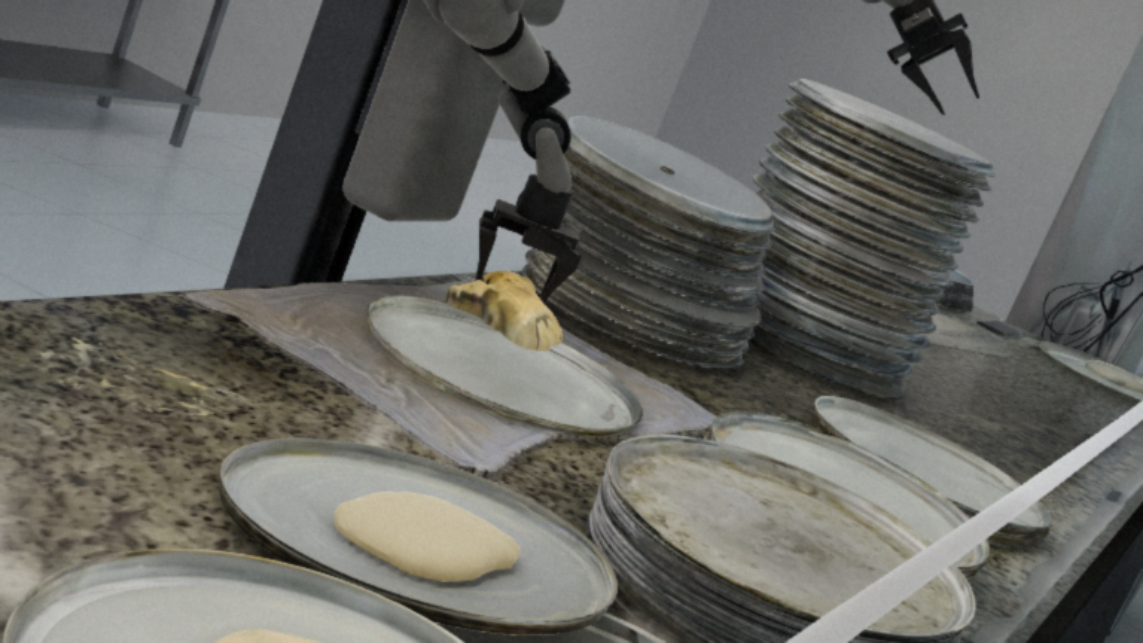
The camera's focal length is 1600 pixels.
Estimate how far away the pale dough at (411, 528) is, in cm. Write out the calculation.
Real span: about 12.9 cm
Edges: (354, 500), (493, 569)
Span in the image = sqrt((493 - 354)^2 + (569 - 500)^2) = 155 px
Distance from the camera = focal length * real span / span in the image = 1600 * 12.9 / 155 = 133.2 cm
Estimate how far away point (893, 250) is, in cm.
247.7
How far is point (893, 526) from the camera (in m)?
1.63
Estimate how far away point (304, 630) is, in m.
1.11
